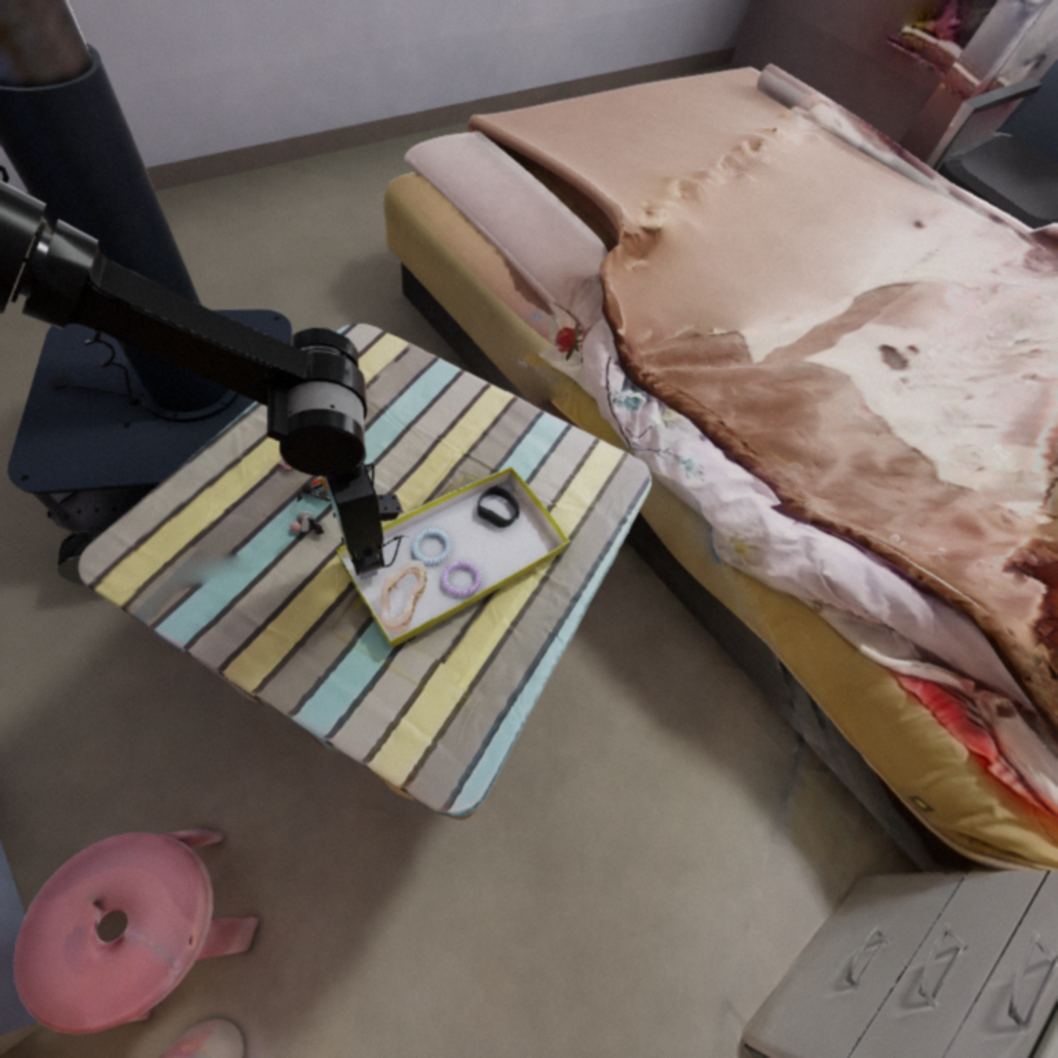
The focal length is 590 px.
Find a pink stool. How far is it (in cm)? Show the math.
Location: (90, 995)
Edges: (93, 844), (156, 1003)
Size in the image = √((156 - 93)² + (1003 - 844)²) = 171 px
Real size ≈ 22.5 cm
Distance from the camera = focal length · real size / size in the image = 590 · 22.5 / 171 = 77.6 cm
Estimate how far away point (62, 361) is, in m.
1.208
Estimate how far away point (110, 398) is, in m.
1.177
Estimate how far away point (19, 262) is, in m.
0.305
